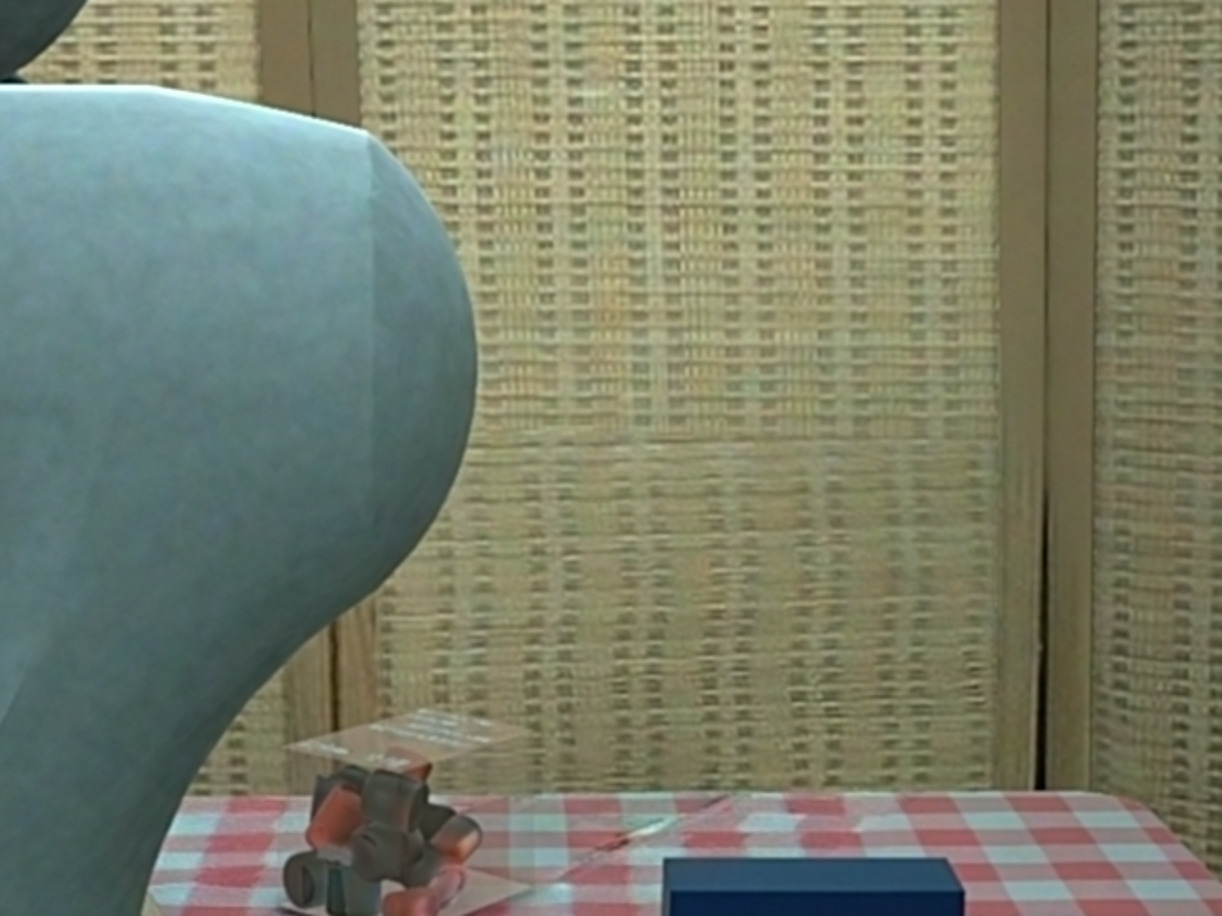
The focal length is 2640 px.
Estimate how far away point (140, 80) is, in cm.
167.6
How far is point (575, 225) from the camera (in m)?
1.698
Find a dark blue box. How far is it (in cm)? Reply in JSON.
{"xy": [705, 898], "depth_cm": 115.7}
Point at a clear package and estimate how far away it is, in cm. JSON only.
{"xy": [418, 856], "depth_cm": 120.2}
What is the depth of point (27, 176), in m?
0.481
